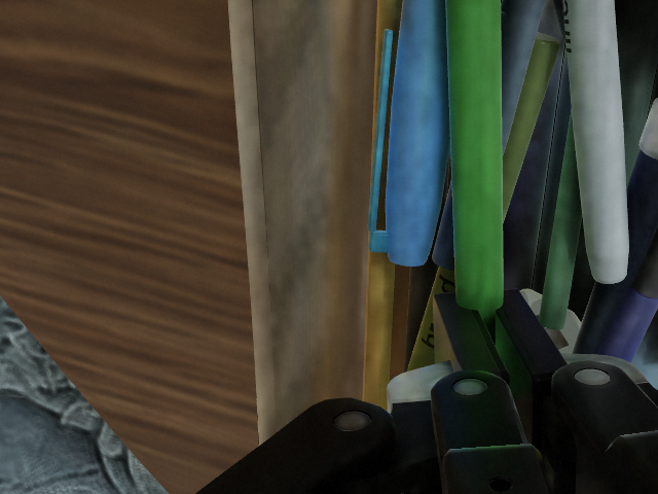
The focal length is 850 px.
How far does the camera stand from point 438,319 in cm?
16.2

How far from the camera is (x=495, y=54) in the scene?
0.144 metres

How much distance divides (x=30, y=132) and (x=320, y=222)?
0.405 feet

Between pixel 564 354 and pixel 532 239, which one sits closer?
pixel 564 354

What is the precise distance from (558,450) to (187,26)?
14.9cm

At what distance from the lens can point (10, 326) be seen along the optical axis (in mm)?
801

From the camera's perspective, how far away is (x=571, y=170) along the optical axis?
165mm

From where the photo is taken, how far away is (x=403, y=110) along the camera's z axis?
153 mm

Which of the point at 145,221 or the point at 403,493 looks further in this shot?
the point at 145,221

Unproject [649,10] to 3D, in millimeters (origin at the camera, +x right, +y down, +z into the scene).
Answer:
(61, -45, 161)

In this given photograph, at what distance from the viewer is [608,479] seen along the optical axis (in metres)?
0.107

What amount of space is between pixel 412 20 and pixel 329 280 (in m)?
0.060

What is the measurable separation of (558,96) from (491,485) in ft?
0.350

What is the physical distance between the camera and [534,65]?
0.504 feet

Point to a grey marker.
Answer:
[595, 154]

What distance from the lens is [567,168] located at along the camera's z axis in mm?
165

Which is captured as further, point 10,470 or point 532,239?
point 10,470

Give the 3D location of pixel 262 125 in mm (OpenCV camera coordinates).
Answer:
(-9, -17, 119)
